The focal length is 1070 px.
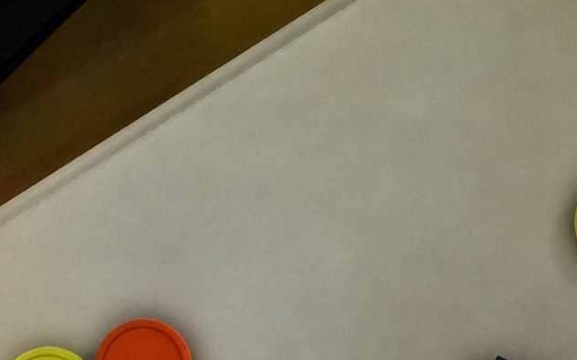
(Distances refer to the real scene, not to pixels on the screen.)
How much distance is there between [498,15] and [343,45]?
5.5 centimetres

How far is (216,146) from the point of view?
373mm

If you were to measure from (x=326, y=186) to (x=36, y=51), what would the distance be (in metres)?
0.700

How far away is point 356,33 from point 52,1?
57.2 cm

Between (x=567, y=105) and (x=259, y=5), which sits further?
(x=259, y=5)

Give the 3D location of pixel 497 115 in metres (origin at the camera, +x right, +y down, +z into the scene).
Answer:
(0.073, -0.023, 0.375)

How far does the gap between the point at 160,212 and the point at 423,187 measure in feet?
0.300

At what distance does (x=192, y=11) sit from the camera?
1.017 metres

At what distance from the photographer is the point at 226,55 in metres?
1.011

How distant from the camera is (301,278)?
14.42 inches

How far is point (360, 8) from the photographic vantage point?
0.380 m

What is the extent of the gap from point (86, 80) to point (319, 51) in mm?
663

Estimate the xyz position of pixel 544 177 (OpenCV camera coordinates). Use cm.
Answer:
(8.8, -0.1, 37.1)

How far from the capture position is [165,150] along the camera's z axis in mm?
373

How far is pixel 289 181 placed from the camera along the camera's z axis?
1.218ft

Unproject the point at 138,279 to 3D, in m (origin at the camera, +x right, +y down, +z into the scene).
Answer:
(-0.051, 0.034, 0.366)

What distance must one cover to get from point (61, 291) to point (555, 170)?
0.175 m

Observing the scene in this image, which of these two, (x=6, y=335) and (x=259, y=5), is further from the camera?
(x=259, y=5)

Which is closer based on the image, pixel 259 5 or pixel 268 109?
pixel 268 109

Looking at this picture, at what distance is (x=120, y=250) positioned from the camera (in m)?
0.368

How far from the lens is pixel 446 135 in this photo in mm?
374
